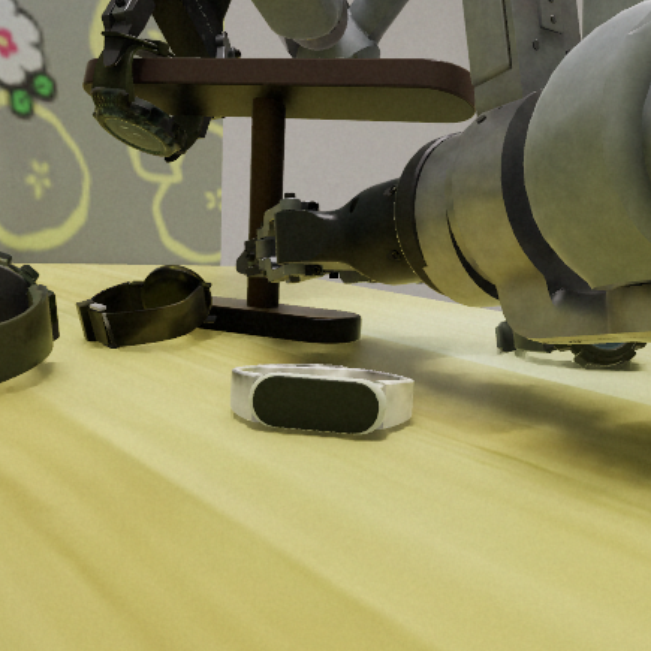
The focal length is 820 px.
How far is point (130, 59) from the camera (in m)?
0.461
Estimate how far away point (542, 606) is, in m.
0.164
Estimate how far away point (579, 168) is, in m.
0.234
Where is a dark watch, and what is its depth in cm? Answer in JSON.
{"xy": [175, 306], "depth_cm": 41.6}
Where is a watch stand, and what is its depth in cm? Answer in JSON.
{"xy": [211, 96], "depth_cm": 47.4}
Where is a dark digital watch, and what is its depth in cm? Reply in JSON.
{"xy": [138, 118], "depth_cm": 46.6}
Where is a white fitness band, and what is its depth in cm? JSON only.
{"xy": [309, 388], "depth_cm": 27.4}
